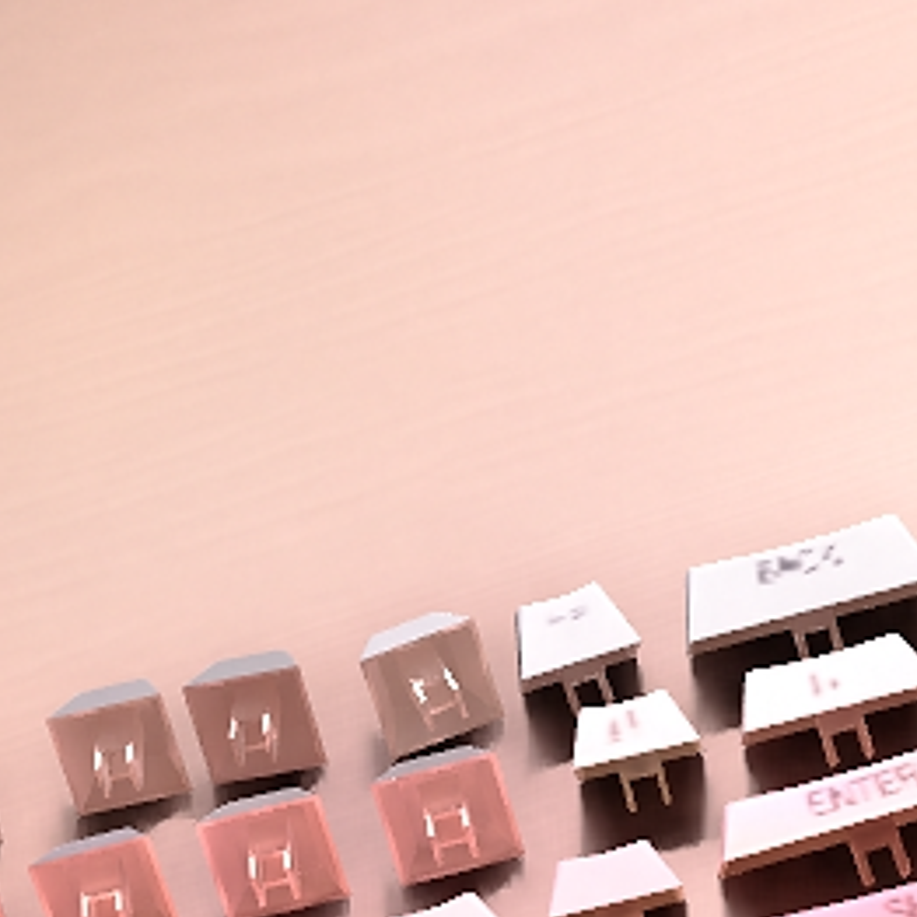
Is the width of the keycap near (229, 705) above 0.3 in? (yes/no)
Yes.

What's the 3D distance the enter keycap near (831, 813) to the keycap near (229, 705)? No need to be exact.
4 in.

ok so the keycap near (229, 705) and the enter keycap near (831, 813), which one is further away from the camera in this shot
The keycap.

